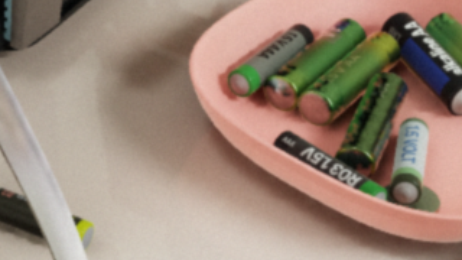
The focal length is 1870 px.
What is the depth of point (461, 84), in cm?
64.8
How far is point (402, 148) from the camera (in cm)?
61.7
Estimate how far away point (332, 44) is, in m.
0.661
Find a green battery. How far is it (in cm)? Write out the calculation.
Location: (357, 150)
Edge pixels: (355, 113), (392, 131)
Size in pixels = sqrt((392 - 355)^2 + (131 - 113)^2) = 41 px
Actual size: about 1.4 cm
Distance from the camera = focal length * actual size / size in pixels = 1870 * 1.4 / 41 = 63.9 cm
